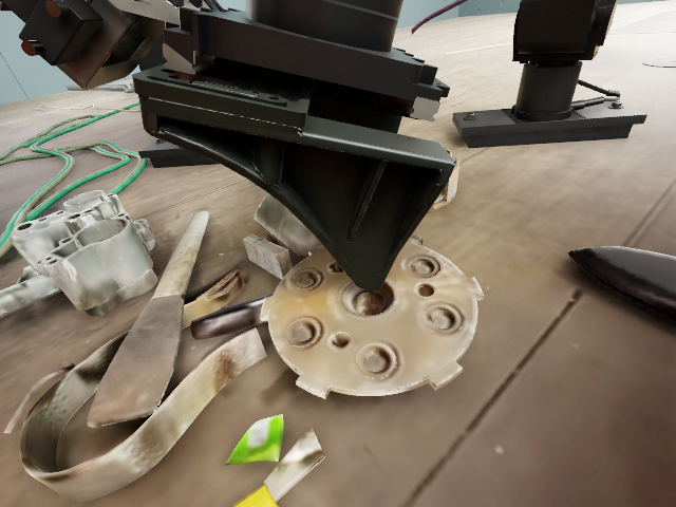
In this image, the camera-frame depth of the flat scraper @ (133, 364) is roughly 6.9 inches.
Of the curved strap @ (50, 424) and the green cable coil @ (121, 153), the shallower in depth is the curved strap.
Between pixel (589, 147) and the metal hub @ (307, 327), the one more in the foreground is the metal hub @ (307, 327).
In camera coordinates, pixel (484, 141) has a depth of 17.0 inches.
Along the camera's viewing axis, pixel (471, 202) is 12.8 inches out.
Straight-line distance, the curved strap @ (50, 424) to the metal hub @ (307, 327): 5.6 inches.
